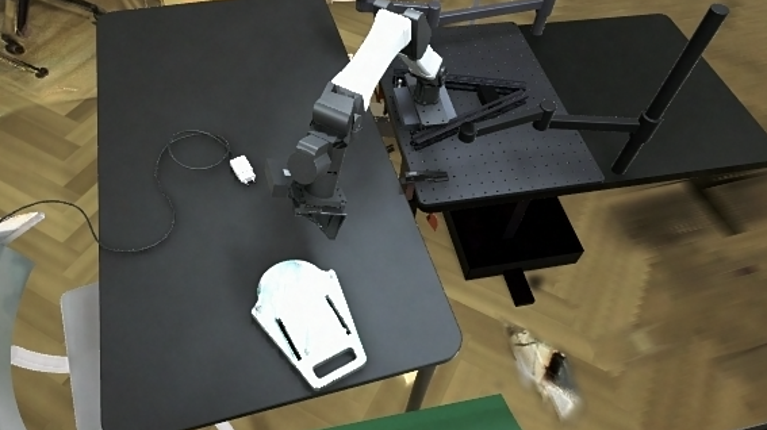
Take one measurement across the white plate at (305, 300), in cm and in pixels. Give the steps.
Actual span ≈ 16.3 cm
Opposite edges: (273, 341), (345, 301)
Span in the image = sqrt((345 - 273)^2 + (341 - 301)^2) = 82 px
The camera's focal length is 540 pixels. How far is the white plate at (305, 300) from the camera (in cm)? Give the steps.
Depth = focal length * actual span / span in the image = 540 * 16.3 / 82 = 107.3 cm
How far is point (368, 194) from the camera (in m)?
1.299
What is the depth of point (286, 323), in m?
1.074
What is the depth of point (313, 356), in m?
1.039
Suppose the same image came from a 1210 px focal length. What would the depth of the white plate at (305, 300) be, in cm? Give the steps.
Depth = focal length * actual span / span in the image = 1210 * 16.3 / 82 = 240.5 cm
